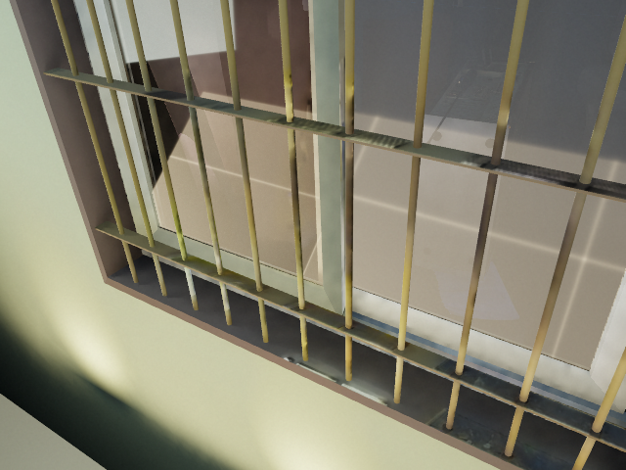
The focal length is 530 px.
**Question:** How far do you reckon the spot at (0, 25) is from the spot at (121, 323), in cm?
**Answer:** 75.3 centimeters

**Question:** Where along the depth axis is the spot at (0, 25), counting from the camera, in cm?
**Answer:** 102.5 centimeters

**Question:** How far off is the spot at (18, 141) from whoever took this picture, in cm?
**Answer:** 121.6 centimeters

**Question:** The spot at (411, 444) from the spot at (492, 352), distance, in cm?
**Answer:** 22.8 centimeters

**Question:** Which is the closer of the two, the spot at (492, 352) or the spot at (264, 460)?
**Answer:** the spot at (492, 352)

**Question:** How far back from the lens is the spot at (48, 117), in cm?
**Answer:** 109.4 centimeters

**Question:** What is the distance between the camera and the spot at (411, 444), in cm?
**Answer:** 97.6 centimeters

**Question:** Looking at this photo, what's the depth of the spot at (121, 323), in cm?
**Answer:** 140.2 centimeters

